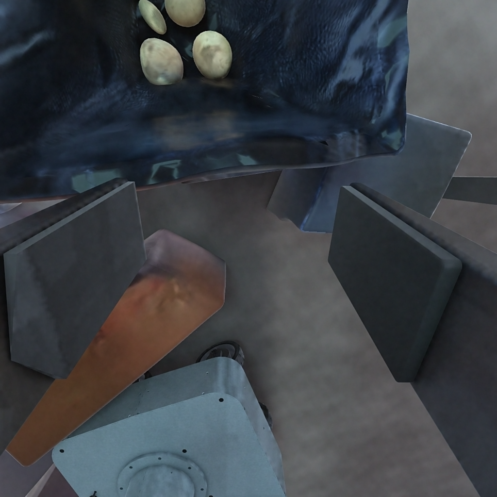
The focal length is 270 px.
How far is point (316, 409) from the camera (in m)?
1.157
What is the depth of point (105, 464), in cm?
75.7
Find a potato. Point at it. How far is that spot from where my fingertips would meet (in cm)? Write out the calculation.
Where the fingertips would meet: at (239, 223), depth ~ 9.4 cm
Potato: at (216, 51), depth ~ 28.3 cm
Ahead = object depth - fingertip depth = 28.3 - 9.4 = 18.9 cm
Right of the fingertips ~ -3.0 cm
Down from the fingertips ~ -19.6 cm
Straight-line distance = sqrt(ahead**2 + right**2 + down**2) = sqrt(18.9**2 + (-3.0)**2 + (-19.6)**2) = 27.4 cm
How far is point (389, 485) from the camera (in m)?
1.276
